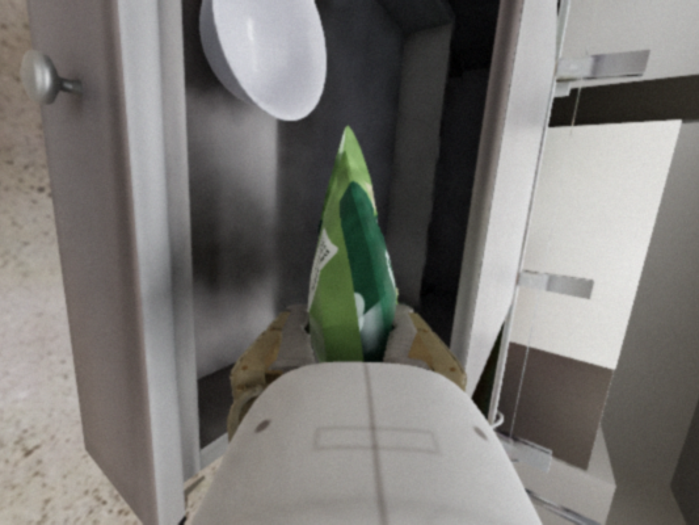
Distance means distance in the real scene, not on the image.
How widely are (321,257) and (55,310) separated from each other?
76.6 cm

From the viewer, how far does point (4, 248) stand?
1.843 ft

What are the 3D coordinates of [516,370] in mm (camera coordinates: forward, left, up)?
(1191, -657, -427)

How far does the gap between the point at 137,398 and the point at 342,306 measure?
15.3cm

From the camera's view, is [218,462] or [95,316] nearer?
[95,316]

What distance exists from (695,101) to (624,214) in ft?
1.111

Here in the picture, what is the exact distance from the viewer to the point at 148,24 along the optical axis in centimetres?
15.2

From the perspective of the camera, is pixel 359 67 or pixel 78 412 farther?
pixel 78 412

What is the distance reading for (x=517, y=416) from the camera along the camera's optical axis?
121.0cm

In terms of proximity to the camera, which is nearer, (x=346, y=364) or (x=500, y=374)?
(x=346, y=364)

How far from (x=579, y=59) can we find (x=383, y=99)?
21.71 inches

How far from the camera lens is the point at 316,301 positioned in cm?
17.2

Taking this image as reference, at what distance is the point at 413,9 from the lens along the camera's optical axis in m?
0.477

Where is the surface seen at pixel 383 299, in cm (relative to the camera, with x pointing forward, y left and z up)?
(15.1, -1.7, -1.9)

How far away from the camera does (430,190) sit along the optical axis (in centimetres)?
56.1

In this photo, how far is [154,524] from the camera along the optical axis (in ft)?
0.678

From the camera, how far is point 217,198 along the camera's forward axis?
0.967 ft
